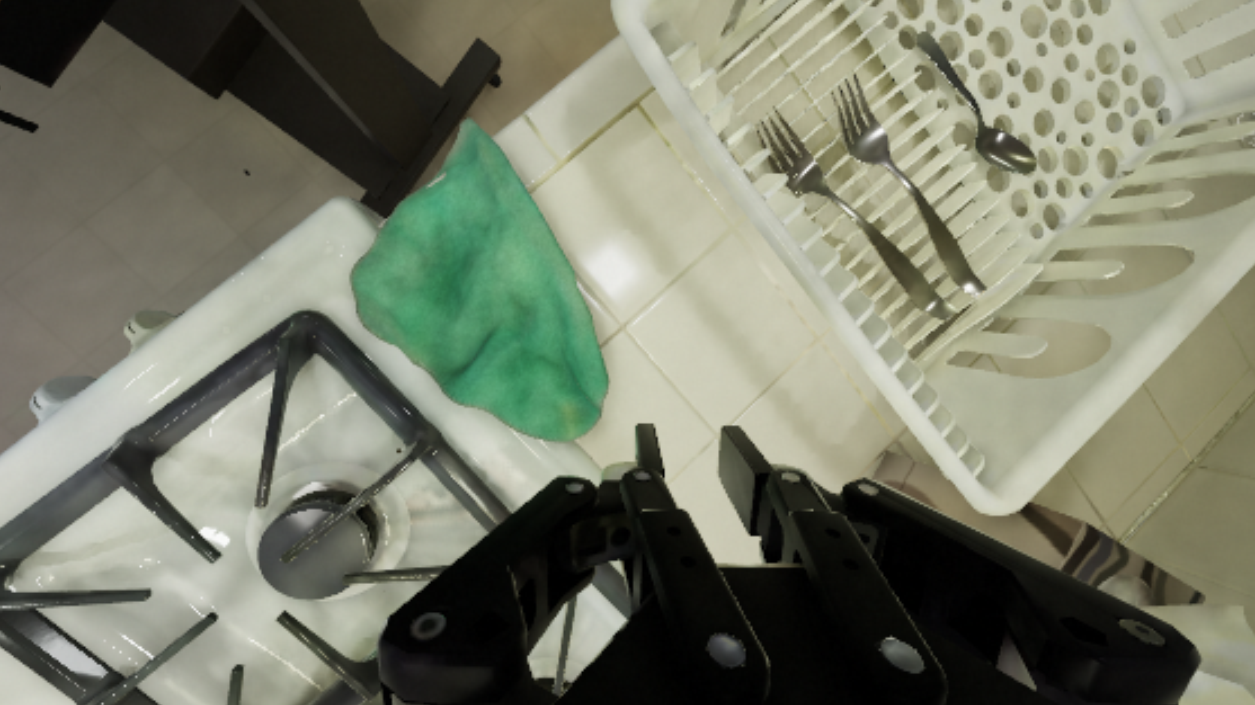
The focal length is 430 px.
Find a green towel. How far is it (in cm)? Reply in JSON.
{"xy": [492, 341], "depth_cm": 27.2}
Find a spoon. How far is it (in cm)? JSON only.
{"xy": [990, 140], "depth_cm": 33.1}
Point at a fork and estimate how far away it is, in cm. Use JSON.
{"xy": [954, 264], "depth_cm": 31.5}
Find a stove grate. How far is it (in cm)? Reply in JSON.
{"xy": [46, 519], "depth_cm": 25.1}
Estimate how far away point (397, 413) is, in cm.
28.5
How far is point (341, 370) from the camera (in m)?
0.28
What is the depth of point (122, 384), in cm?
25.6
